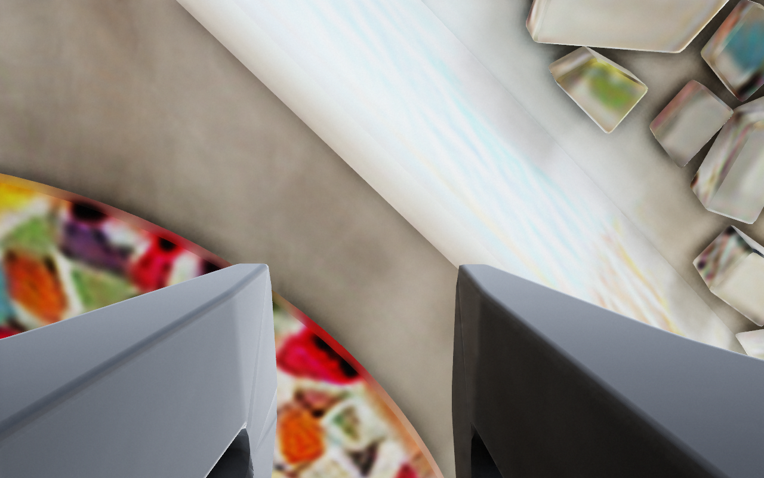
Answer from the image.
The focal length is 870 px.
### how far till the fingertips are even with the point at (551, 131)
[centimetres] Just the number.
6.9

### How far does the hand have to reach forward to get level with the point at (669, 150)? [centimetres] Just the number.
6.4

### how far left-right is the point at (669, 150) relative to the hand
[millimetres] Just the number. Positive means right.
46

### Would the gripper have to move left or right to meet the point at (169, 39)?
left

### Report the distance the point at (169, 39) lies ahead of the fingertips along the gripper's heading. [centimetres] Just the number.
7.2

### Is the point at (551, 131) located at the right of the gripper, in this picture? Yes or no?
Yes.

